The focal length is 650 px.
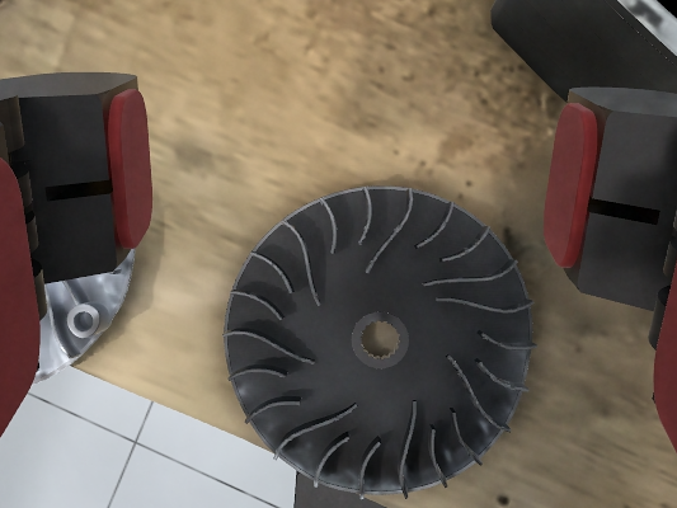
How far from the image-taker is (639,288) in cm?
13.0

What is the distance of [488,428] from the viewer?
0.259m

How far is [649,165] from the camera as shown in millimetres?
123

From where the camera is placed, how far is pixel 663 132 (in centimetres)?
12.0

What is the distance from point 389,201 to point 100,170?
0.146 metres

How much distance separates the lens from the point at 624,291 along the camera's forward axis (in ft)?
0.432

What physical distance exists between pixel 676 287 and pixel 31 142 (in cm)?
11.3

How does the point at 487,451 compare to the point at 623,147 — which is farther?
the point at 487,451

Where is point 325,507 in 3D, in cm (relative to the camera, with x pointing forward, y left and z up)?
(78.5, 1.6, -30.8)

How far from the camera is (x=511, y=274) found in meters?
0.258

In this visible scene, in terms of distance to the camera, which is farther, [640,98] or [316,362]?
[316,362]

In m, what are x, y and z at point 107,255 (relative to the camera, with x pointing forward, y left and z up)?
(0.137, 0.050, 0.000)

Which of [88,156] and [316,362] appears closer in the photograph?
[88,156]

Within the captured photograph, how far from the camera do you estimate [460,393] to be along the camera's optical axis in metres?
0.260

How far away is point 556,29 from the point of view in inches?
9.14

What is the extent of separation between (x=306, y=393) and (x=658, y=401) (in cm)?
18.2

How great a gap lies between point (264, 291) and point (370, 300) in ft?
0.140

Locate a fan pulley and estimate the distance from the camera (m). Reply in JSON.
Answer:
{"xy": [343, 400], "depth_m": 0.261}
